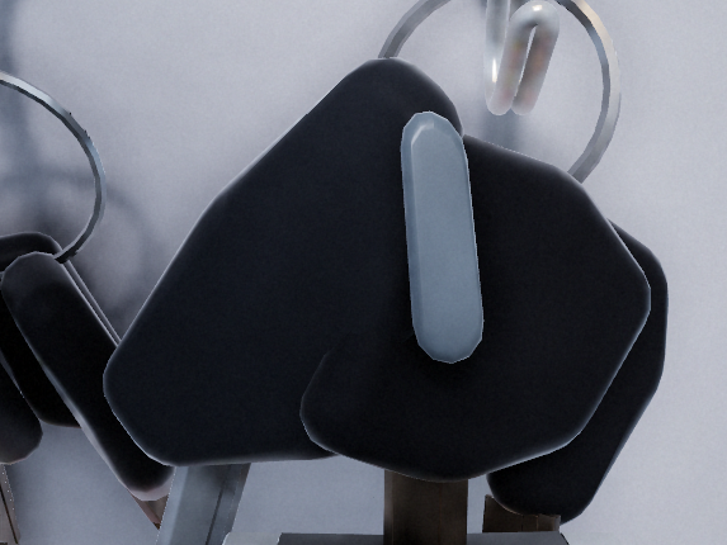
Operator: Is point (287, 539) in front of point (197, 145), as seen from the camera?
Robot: Yes.
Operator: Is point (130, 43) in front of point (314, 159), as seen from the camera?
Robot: No.
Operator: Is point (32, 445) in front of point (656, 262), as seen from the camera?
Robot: No.
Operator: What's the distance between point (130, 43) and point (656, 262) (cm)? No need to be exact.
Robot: Approximately 6 cm.
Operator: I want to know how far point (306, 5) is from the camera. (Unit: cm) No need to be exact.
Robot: About 10 cm.
